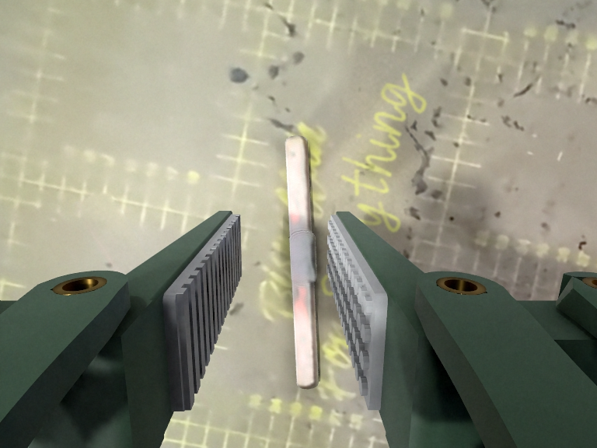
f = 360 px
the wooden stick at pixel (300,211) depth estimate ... 174 mm
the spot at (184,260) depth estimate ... 70 mm
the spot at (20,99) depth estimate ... 175 mm
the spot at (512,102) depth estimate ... 176 mm
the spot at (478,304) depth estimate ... 41 mm
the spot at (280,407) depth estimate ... 182 mm
